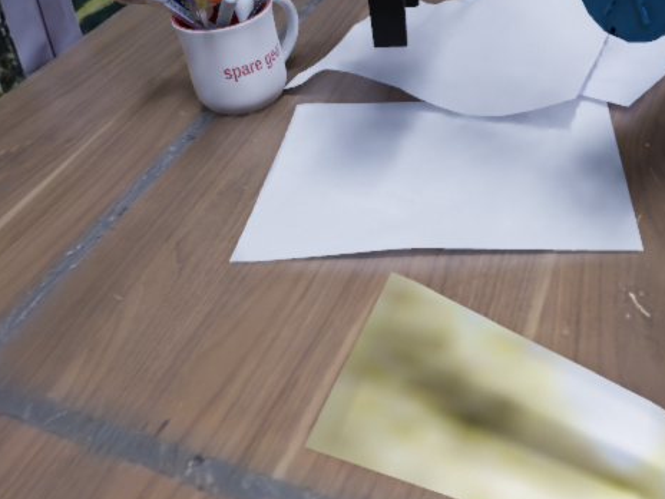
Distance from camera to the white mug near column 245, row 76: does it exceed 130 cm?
No.
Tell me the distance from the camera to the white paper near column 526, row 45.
Roughly 65 cm.
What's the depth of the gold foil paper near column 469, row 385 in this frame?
Roughly 39 cm.
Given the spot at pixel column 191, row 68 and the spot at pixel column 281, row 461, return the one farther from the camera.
The spot at pixel column 191, row 68.
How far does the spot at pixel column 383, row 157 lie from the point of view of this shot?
Roughly 57 cm.
